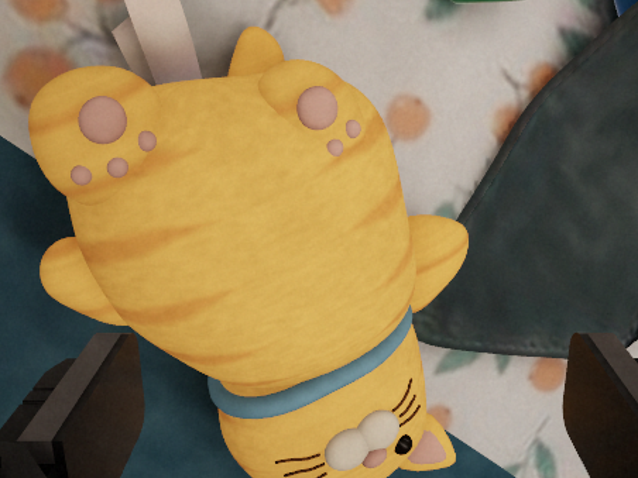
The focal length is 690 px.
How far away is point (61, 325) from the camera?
30.5 centimetres

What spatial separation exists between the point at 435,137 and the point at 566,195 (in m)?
0.083

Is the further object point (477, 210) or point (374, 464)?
point (477, 210)

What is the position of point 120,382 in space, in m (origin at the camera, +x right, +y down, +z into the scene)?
(-0.036, 0.026, 0.127)

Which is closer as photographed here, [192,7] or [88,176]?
[88,176]

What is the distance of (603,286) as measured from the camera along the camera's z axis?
39.0 centimetres

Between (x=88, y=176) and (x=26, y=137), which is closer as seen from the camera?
(x=88, y=176)

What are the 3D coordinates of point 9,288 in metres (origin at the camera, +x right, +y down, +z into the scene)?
(-0.129, 0.021, 0.293)

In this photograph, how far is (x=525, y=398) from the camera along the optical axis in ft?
1.342

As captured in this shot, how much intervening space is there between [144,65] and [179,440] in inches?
7.16

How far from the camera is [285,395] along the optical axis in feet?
0.850

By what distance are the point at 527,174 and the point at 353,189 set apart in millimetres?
154

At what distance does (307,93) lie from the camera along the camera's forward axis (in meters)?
0.219

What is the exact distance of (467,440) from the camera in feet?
1.321

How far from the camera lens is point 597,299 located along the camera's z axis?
0.391m

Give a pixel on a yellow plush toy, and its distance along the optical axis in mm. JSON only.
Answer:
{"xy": [191, 237], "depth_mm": 217}

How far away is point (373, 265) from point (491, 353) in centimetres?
16.5

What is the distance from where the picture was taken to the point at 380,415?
0.269 m
